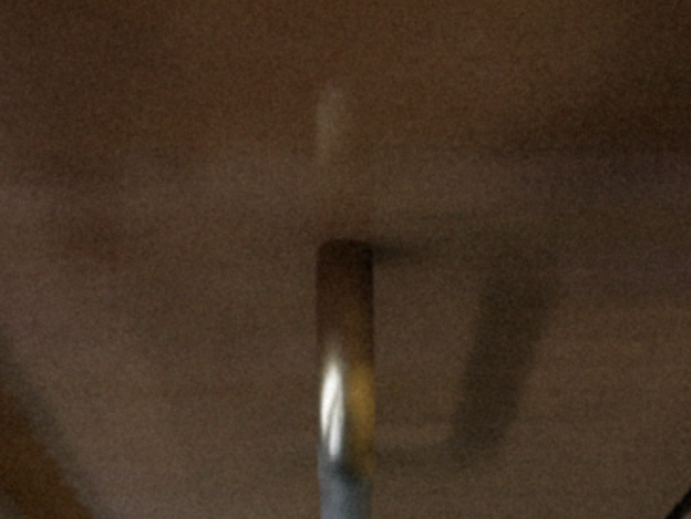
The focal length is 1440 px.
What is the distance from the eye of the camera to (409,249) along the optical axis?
0.676 feet

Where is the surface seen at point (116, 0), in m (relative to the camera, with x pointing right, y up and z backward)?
(-0.024, 0.027, -0.149)

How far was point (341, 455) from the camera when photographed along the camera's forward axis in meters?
0.197

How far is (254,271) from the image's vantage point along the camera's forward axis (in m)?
0.213

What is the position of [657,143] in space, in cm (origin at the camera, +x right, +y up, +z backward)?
(3.8, 1.4, -17.8)

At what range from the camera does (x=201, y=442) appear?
0.293m

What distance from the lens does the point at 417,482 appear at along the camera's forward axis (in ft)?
1.053

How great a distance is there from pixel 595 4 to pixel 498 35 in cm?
1.1

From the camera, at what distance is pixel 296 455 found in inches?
11.87

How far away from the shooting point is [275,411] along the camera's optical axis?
274 millimetres

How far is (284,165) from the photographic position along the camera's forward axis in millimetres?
182

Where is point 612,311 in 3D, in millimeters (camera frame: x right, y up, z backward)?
(42, -8, -228)

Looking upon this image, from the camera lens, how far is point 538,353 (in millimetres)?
246
